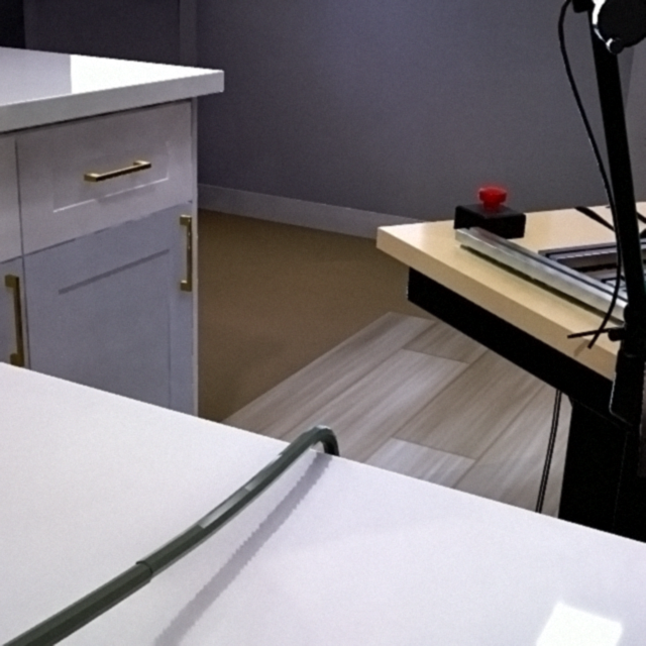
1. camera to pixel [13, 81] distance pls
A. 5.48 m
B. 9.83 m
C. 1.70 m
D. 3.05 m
C. 1.70 m
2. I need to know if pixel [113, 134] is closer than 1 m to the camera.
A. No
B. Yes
A. No
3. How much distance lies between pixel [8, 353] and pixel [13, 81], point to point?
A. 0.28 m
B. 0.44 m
B. 0.44 m
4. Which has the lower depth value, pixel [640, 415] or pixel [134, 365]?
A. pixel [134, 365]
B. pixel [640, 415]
B. pixel [640, 415]
